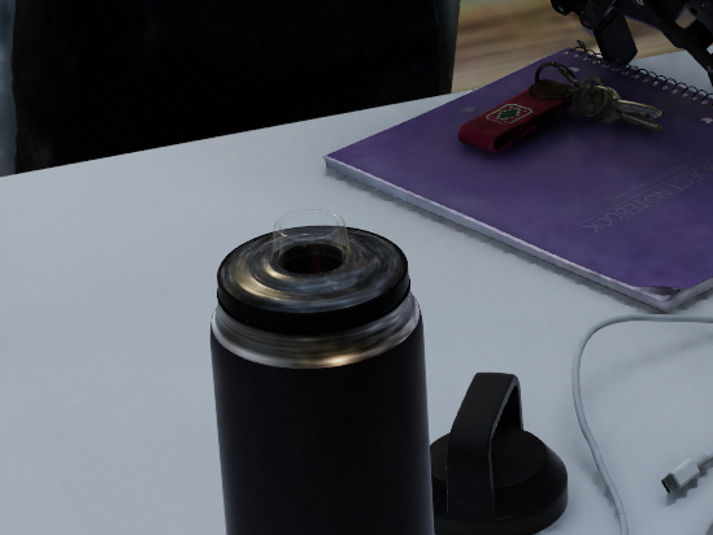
In this image, the depth of the dark bottle seen at <298, 516> is roughly 1.2 meters.
Of the two, the surface at <596, 108> and the surface at <465, 69>, the farther is the surface at <465, 69>.
Comparing the surface at <275, 400> and the small red key fob seen at <608, 107>, the smaller distance from the camera belongs to the surface at <275, 400>.
The z-distance from the camera to the surface at <469, 374> is 1.6 meters.
The distance from the camera to the surface at <514, 469> is 1.4 meters.
Judging by eye, the surface at <552, 533> is 1.4 meters from the camera.
